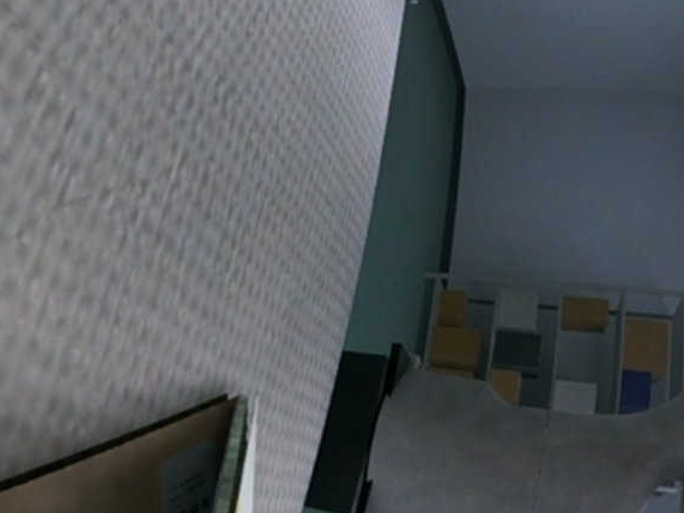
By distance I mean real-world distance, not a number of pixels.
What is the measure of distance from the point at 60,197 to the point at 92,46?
5.2cm

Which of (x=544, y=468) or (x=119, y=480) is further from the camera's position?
(x=544, y=468)

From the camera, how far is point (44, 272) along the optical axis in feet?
0.52

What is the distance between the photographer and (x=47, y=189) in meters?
0.16

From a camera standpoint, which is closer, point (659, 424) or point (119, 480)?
point (119, 480)

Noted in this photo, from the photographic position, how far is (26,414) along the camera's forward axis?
15.1cm

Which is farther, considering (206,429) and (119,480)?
(206,429)

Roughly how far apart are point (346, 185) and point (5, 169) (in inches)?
10.45

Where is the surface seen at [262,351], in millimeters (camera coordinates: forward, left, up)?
(289, 39, -47)

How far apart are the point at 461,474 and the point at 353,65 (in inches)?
12.72

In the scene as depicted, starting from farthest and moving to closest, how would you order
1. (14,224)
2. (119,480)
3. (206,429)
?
1. (206,429)
2. (119,480)
3. (14,224)

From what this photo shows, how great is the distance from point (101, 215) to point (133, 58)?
0.191 ft

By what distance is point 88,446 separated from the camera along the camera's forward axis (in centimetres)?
17.5

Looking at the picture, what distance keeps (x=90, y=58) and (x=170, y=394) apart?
5.07 inches

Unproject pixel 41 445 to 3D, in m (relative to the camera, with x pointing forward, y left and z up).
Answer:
(0.156, 0.090, -0.057)

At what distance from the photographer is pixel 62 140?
16.3 cm

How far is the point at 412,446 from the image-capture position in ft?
1.54

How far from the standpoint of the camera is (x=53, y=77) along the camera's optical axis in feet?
0.52

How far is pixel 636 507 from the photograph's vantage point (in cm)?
41.0

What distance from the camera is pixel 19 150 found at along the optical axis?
0.483 feet

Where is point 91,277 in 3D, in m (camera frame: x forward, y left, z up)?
(0.177, 0.079, -0.006)

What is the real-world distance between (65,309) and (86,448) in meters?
0.05

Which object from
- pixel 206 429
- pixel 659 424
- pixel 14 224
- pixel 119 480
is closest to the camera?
pixel 14 224
